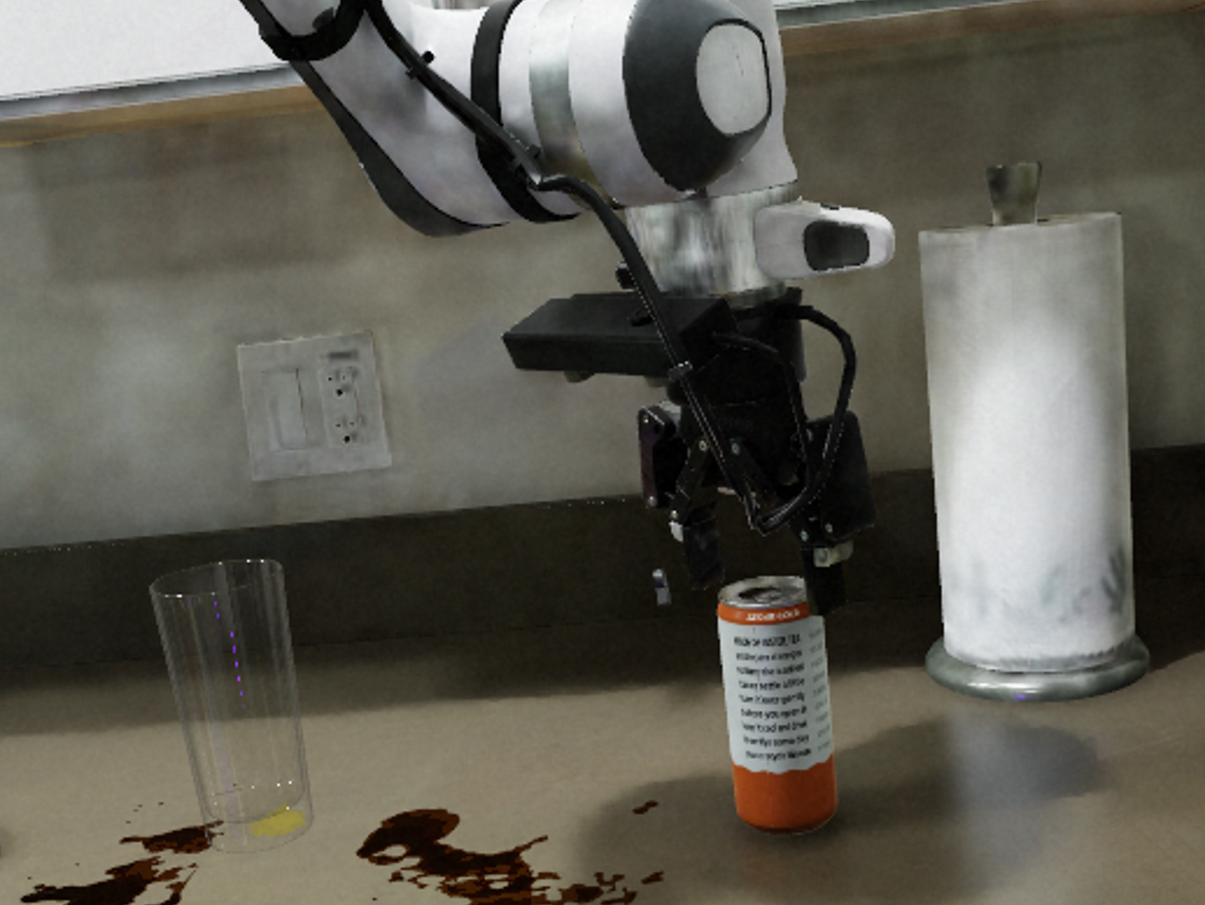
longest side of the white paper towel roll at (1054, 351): 28.5 centimeters
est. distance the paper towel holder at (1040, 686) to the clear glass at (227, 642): 50.9 centimeters
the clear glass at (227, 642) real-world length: 17.2 centimeters
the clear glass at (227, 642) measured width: 6.8 centimeters
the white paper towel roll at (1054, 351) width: 12.3 centimeters
